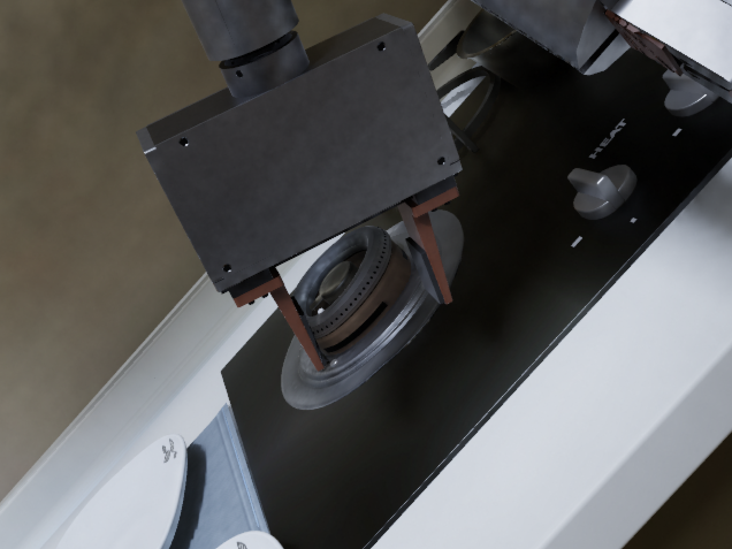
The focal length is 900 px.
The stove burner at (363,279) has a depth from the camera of 68.4 cm.
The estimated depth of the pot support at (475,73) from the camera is 87.8 cm.
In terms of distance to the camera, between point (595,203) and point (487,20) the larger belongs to point (487,20).
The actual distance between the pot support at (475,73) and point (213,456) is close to 43.8 cm.
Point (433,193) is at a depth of 47.8 cm.
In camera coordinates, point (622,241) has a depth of 54.2 cm.
